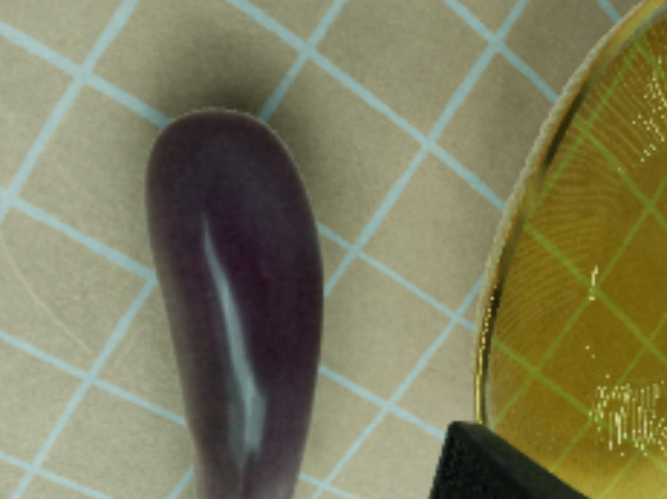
1. Is the spot at 1,353 further away from the camera than the amber yellow plate at 645,327?
a. No
b. Yes
a. No
2. Camera distance of the purple eggplant at 261,364?
a. 0.34 m
b. 0.17 m
b. 0.17 m
3. What is the depth value of the spot at 1,399?
a. 0.04 m
b. 0.09 m
c. 0.02 m
d. 0.19 m
d. 0.19 m
4. Compute the depth of the spot at 27,442 in camera coordinates.
a. 0.09 m
b. 0.20 m
b. 0.20 m
5. Depth of the spot at 417,333 from the viewer?
a. 0.39 m
b. 0.24 m
b. 0.24 m
